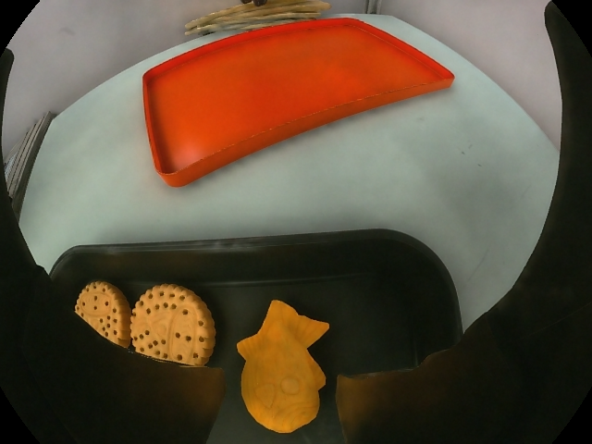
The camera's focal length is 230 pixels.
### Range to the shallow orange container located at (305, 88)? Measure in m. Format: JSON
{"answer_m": 0.186}

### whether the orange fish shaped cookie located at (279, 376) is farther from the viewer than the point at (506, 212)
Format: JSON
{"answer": false}

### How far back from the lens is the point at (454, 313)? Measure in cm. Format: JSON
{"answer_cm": 8.2}

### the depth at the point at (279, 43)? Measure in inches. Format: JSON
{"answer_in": 9.3}

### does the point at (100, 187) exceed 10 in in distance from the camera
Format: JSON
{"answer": false}

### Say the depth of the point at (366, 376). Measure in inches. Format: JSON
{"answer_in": 2.1}

